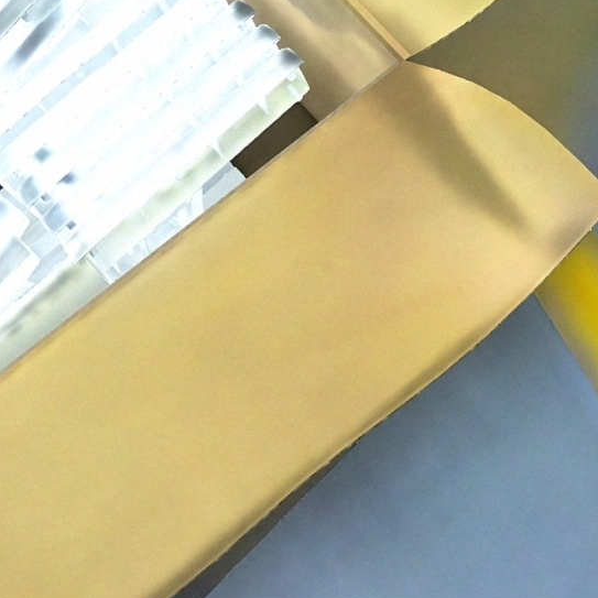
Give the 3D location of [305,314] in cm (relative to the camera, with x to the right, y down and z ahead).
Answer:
(0.4, 1.0, 84.5)

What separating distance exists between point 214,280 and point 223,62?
19.8 cm

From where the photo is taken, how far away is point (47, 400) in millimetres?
862

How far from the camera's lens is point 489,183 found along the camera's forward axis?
2.741 feet

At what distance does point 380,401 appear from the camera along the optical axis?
820 millimetres

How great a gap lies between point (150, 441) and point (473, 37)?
1.990 ft

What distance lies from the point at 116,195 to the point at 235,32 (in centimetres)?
16.8

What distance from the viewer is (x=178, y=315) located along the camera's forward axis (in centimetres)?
86.1

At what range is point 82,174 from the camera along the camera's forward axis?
1.033 metres

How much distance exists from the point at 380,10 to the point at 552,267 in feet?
0.705

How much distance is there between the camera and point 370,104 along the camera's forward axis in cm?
88.1

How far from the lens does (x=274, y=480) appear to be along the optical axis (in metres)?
0.816

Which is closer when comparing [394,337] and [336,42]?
[394,337]

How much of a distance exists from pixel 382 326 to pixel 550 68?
0.524 metres

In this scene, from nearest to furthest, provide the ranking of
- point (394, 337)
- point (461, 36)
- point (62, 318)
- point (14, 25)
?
point (394, 337) → point (62, 318) → point (14, 25) → point (461, 36)

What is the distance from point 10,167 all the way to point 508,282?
0.374 meters

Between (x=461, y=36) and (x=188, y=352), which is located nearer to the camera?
(x=188, y=352)

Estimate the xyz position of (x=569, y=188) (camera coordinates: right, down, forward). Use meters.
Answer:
(0.163, -0.066, 0.821)

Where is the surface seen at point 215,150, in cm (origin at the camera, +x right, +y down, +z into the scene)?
(-6.3, -11.2, 102.7)

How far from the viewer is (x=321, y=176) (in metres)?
0.871

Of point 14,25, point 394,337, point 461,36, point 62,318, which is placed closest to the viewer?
point 394,337

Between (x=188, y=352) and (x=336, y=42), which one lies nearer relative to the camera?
(x=188, y=352)

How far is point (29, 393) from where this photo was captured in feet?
2.843
